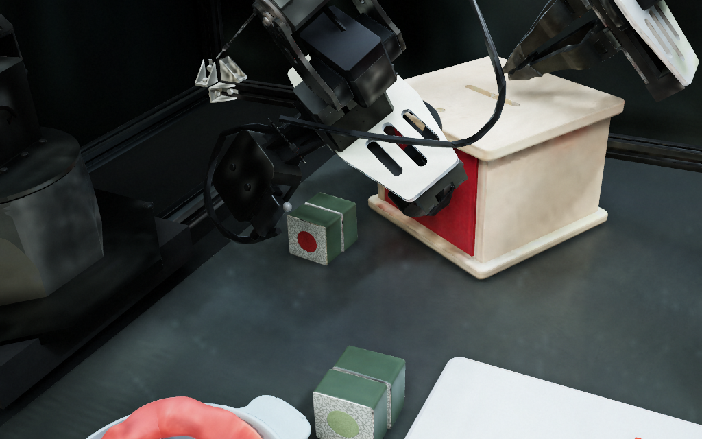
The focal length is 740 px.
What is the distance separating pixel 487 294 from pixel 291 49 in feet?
0.798

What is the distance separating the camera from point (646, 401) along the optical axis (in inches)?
17.44

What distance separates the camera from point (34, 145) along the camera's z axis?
51.3 cm

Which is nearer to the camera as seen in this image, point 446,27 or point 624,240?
point 624,240

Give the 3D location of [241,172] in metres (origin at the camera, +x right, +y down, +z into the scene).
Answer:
(-0.069, -0.030, 0.466)

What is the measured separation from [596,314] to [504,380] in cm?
10.4

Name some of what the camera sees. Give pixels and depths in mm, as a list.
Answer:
- green block (315, 238): 573 mm
- sushi slice (334, 402): 405 mm

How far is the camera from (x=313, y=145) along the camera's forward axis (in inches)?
18.25

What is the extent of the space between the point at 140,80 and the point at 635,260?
1.803 ft

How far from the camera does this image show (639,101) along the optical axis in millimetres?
717

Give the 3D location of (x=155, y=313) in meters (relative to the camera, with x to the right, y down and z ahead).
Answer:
(-0.142, 0.068, 0.534)

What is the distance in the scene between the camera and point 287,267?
0.581 metres

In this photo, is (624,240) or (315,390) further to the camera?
(624,240)

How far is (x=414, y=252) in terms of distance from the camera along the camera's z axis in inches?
23.36

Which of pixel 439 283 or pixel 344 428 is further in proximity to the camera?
pixel 439 283

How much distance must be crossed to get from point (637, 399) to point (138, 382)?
12.22 inches

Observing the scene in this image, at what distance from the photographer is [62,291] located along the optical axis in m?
0.488

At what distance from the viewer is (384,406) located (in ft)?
1.359
